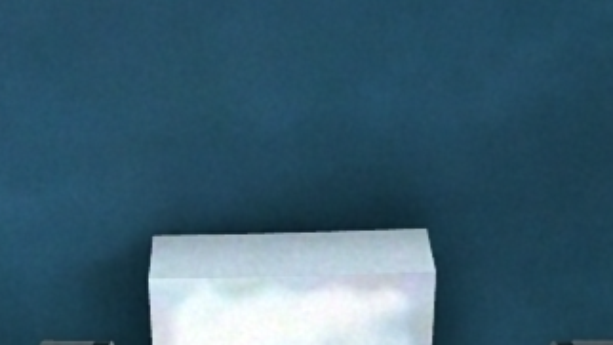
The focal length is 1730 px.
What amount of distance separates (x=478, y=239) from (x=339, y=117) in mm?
22

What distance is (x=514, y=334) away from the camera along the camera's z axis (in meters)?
0.202

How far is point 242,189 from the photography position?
0.639 feet

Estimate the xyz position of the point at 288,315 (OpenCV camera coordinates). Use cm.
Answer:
(-0.2, 1.6, 18.8)

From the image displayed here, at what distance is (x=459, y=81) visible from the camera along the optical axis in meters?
0.190

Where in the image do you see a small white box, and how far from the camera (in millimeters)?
(307, 323), 189 millimeters

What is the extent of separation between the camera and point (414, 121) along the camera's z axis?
0.192 m

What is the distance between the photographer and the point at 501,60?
0.620 feet

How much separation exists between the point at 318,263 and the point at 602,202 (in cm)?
3.3

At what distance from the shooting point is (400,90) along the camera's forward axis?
19.0cm

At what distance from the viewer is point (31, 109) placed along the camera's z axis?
0.625 feet

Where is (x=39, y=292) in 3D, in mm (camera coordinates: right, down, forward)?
(-31, 14, 199)

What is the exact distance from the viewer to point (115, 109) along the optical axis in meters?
0.191
